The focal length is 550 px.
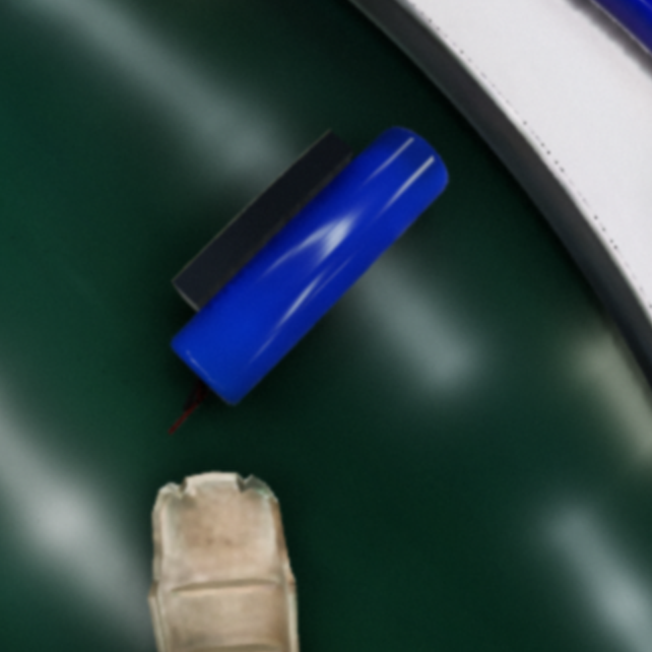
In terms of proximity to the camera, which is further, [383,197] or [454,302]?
[454,302]

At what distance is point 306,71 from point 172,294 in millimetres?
65

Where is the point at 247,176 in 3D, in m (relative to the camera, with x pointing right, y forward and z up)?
(-0.017, 0.121, 0.034)

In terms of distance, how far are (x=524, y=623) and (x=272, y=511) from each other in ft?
0.251

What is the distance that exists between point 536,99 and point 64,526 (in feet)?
0.494

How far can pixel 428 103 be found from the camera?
131 mm

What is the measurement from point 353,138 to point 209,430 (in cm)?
7.6

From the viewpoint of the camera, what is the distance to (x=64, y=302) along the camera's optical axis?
0.367 ft

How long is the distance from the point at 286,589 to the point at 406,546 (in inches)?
1.20

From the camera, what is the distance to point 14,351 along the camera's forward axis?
4.28 inches

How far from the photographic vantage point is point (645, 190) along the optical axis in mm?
124

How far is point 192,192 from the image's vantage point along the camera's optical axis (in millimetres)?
119

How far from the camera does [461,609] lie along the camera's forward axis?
12.0 cm

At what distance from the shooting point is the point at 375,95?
0.129 m

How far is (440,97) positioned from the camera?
0.432ft

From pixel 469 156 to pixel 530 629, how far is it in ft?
0.399

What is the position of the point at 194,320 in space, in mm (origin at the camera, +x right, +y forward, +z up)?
(-25, 103, 1)

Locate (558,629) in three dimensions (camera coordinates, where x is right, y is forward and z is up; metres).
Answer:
(0.067, 0.124, -0.079)

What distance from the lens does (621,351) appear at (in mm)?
134
